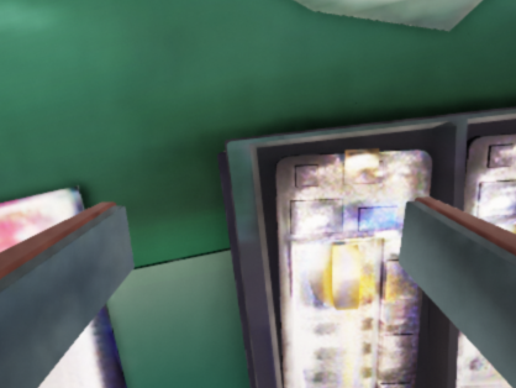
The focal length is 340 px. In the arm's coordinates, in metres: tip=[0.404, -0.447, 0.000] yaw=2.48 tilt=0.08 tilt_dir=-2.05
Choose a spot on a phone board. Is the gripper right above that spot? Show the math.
Phone board: pixel (373, 305)
Going straight down, the gripper lands at: (264, 192)
Offset right in the image ≈ 0.058 m
Offset up in the image ≈ -0.061 m
Image right, in the arm's axes = (cos(yaw), sin(yaw)) = (cos(2.48), sin(2.48)) = (-0.789, 0.614)
Image up, in the arm's axes = (-sin(yaw), cos(yaw)) = (-0.614, -0.789)
Move = offset right · image right + offset up · image up = 0.058 · (-0.789, 0.614) + (-0.061) · (-0.614, -0.789) = (-0.008, 0.084) m
New position = tip + move = (0.404, -0.447) + (-0.008, 0.084) = (0.396, -0.363) m
Length of the move = √((-0.008)² + 0.084²) = 0.084 m
Lined up (within 0.02 m)? 0.084 ≥ 0.02, so no
